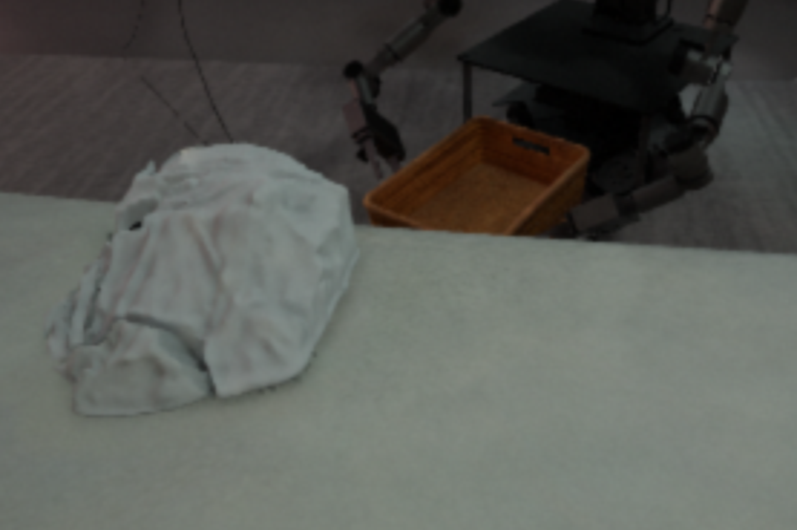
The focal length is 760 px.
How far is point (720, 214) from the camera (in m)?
1.812
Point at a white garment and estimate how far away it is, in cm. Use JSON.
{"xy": [105, 387], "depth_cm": 72.0}
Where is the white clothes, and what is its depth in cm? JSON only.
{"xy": [234, 254], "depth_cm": 78.5}
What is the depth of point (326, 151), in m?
2.064
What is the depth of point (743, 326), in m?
0.809
